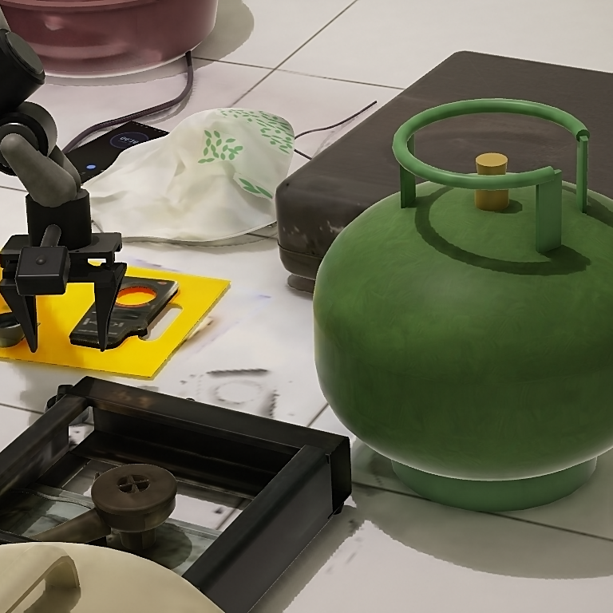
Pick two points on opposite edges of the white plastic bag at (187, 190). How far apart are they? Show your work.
True size ≈ 12.9 cm
Endpoints: (187, 117), (187, 240)
Apparent size = 240 - 117 = 123 px
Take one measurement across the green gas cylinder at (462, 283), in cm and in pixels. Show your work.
True size ≈ 34.4 cm
Endpoints: (462, 100), (462, 509)
Apparent size = 509 - 100 = 409 px
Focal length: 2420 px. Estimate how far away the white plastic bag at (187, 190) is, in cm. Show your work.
Distance = focal length · true size / apparent size = 2420 · 12.9 / 123 = 253.8 cm
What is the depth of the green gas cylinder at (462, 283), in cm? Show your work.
Distance = focal length · true size / apparent size = 2420 · 34.4 / 409 = 203.5 cm
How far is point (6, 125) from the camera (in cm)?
211.5
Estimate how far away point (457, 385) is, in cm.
190.7
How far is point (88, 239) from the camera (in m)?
2.16
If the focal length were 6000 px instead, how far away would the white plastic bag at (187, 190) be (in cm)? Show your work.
Distance = focal length · true size / apparent size = 6000 · 12.9 / 123 = 629.3 cm
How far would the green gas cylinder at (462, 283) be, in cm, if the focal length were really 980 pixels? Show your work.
Distance = focal length · true size / apparent size = 980 · 34.4 / 409 = 82.4 cm
